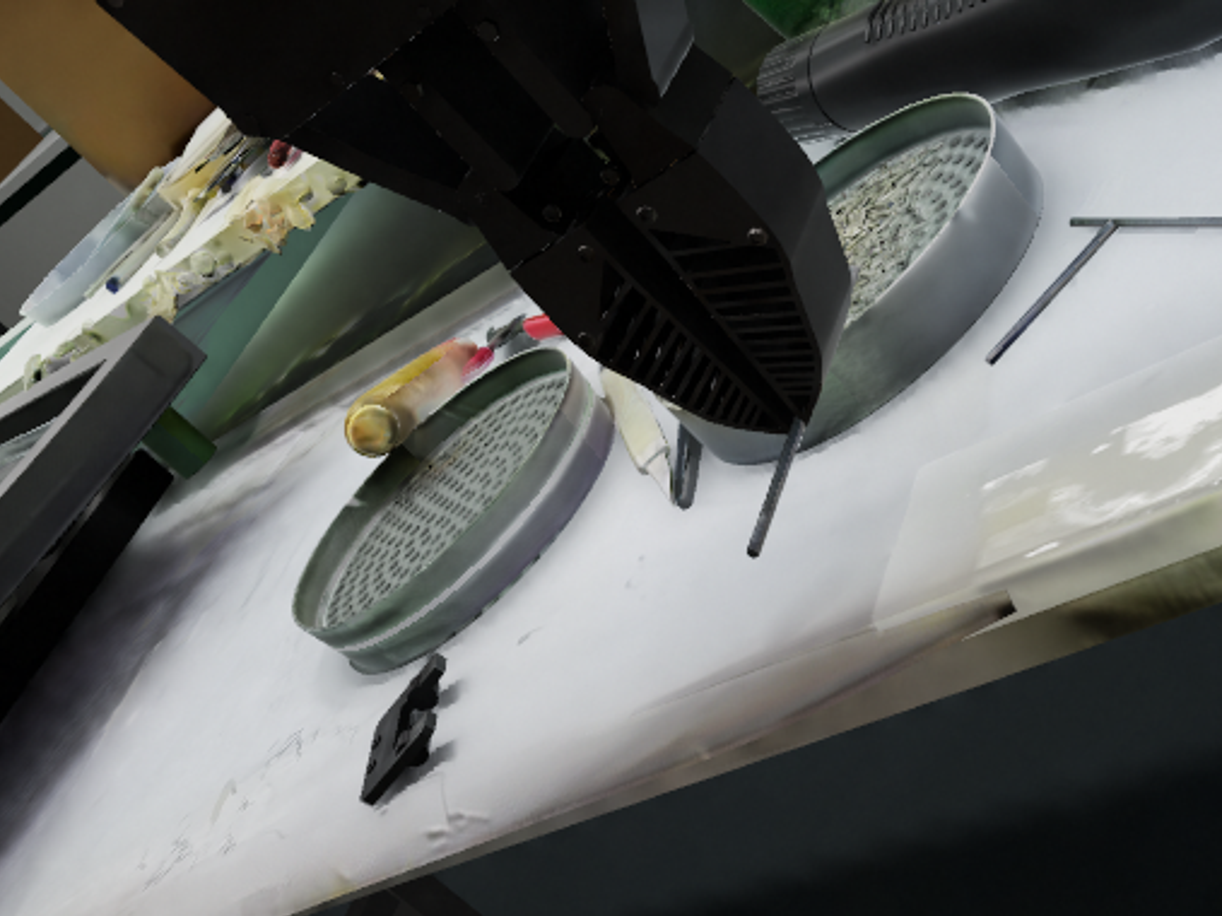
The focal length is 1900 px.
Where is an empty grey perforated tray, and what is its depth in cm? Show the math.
Pixel: (406, 524)
Endpoints: (325, 645), (588, 383)
Size in the image = √((588 - 325)² + (645 - 383)²) = 371 px
Physical size ≈ 10.8 cm
Depth = focal length · physical size / size in the image = 1900 · 10.8 / 371 = 55.3 cm
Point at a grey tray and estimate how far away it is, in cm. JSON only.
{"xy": [982, 177], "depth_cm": 45.9}
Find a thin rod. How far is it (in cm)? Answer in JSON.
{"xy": [786, 454], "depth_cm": 37.9}
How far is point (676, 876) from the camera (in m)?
1.83
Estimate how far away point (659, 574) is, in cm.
47.9
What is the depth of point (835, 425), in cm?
46.3
